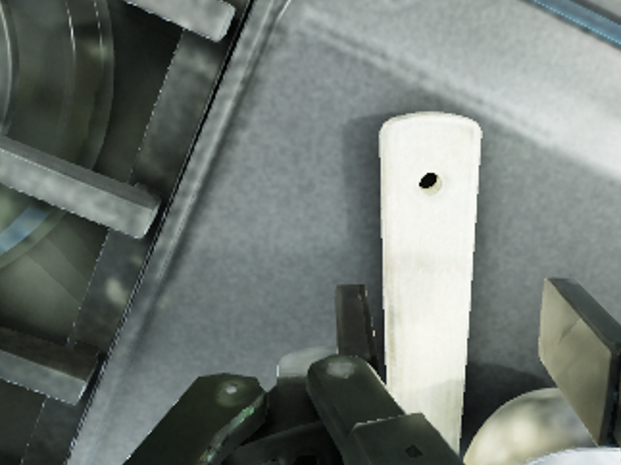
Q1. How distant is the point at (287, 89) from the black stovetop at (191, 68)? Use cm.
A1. 3.3 centimeters

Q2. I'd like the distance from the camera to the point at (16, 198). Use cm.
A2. 23.9 centimeters

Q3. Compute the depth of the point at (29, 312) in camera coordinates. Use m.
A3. 0.260 meters

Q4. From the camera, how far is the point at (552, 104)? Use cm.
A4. 19.4 centimeters

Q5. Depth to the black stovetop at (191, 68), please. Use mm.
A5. 202 millimeters

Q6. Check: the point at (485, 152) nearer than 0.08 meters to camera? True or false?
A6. False

